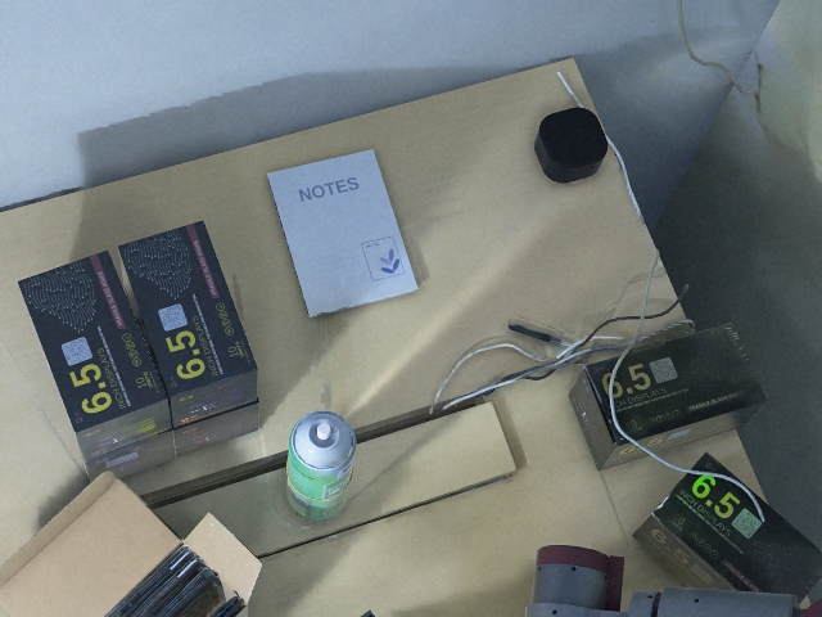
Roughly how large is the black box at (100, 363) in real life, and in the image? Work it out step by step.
Real span ≈ 19.3 cm
Edge pixels: (63, 264), (130, 443)
Span in the image = √((130 − 63)² + (443 − 264)²) = 191 px
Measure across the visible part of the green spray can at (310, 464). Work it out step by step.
Real span ≈ 6.7 cm
Edge pixels: (286, 462), (353, 469)
Span in the image = √((353 − 286)² + (469 − 462)²) = 67 px
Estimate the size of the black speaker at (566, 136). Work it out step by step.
Real span ≈ 8.5 cm
Edge pixels: (557, 112), (584, 178)
Span in the image = √((584 − 557)² + (178 − 112)²) = 71 px
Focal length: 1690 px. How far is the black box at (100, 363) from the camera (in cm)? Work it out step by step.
Distance = focal length × real span ÷ span in the image = 1690 × 19.3 ÷ 191 = 170.8 cm
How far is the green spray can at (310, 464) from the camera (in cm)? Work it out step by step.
Distance = focal length × real span ÷ span in the image = 1690 × 6.7 ÷ 67 = 169.0 cm
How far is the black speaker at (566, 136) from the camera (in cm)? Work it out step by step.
Distance = focal length × real span ÷ span in the image = 1690 × 8.5 ÷ 71 = 202.3 cm
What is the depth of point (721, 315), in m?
2.620
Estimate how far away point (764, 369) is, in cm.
250.8
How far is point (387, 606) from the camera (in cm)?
180.6
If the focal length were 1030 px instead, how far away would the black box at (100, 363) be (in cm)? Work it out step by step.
Distance = focal length × real span ÷ span in the image = 1030 × 19.3 ÷ 191 = 104.1 cm
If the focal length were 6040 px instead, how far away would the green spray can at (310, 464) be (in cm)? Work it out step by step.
Distance = focal length × real span ÷ span in the image = 6040 × 6.7 ÷ 67 = 604.0 cm
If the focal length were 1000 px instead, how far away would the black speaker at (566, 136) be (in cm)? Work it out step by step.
Distance = focal length × real span ÷ span in the image = 1000 × 8.5 ÷ 71 = 119.7 cm
